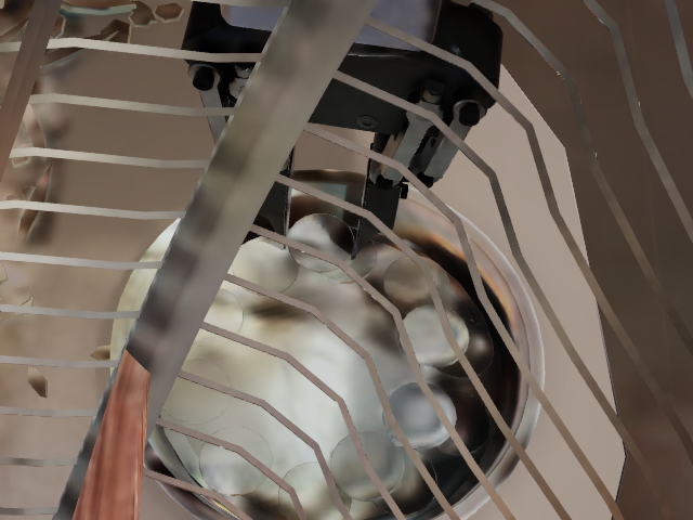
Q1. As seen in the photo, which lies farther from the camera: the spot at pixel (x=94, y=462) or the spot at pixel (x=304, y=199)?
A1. the spot at pixel (x=304, y=199)

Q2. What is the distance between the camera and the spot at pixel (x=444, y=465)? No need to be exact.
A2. approx. 18 inches

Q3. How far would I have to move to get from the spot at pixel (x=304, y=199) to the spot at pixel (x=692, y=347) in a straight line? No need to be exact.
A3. approx. 14 inches

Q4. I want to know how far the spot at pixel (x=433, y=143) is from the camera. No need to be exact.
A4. approx. 16 inches

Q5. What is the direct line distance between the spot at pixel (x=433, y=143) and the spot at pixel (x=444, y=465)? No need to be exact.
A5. approx. 4 inches

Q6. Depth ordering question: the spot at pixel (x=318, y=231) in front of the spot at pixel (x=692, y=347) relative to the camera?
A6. no

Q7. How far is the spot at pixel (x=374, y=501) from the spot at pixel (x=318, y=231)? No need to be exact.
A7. approx. 4 inches

